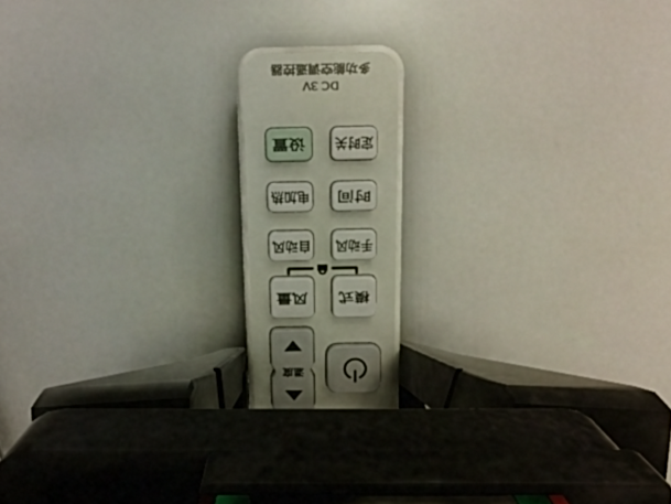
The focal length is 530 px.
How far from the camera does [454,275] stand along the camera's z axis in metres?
0.15

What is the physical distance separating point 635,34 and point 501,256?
0.210 ft

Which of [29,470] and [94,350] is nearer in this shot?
[29,470]

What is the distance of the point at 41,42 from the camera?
0.406ft

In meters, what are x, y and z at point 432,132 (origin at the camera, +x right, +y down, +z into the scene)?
(0.025, -0.031, 0.136)

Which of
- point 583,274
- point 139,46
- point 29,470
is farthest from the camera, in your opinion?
point 583,274

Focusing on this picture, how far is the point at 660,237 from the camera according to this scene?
5.78 inches

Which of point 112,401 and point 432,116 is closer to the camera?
point 112,401

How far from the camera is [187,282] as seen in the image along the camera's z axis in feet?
0.46

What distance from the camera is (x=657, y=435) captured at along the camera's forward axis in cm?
7.2

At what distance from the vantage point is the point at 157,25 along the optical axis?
12.5 centimetres

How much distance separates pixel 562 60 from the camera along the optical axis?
5.28 inches

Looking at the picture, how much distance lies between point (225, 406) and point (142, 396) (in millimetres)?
28

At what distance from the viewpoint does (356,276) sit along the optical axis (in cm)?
11.9

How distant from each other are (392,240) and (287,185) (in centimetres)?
2.6

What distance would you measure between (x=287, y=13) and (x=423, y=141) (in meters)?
0.05

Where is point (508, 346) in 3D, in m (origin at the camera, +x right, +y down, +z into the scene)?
(0.047, 0.025, 0.151)
